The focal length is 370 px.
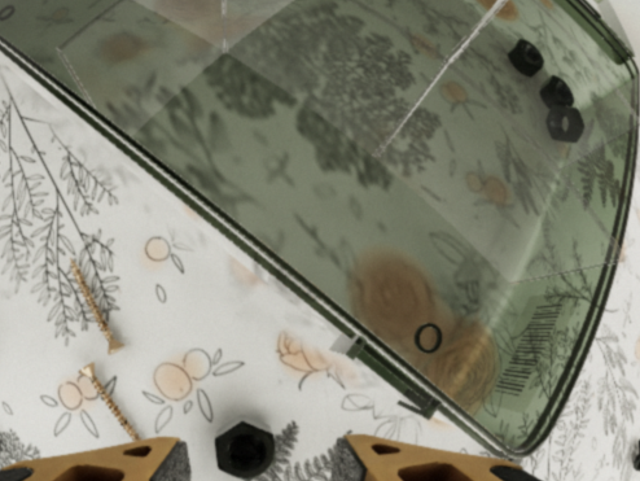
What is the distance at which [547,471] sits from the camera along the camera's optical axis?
0.126m

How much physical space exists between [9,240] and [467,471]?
15.0 centimetres

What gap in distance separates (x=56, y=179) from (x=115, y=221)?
0.031 metres

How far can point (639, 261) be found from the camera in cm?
16.6

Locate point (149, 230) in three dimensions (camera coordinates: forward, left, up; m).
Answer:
(0.113, 0.055, 0.004)

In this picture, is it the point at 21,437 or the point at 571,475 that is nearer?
the point at 21,437

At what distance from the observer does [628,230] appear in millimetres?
168

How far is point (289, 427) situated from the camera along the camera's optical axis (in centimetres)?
10.9

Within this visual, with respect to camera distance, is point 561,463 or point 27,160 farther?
point 561,463

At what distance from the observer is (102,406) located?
96 millimetres

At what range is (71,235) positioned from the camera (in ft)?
0.348

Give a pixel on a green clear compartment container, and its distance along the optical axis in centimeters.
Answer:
[371,113], 11.4 centimeters

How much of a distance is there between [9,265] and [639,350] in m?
0.305

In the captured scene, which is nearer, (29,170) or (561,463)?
(29,170)

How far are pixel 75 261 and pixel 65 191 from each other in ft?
0.087

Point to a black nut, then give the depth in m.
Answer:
(224,441), 0.093 m

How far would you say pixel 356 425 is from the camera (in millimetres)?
113

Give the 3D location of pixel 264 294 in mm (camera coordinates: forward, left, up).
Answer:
(116, 17, -17)

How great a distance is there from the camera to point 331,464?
0.356ft
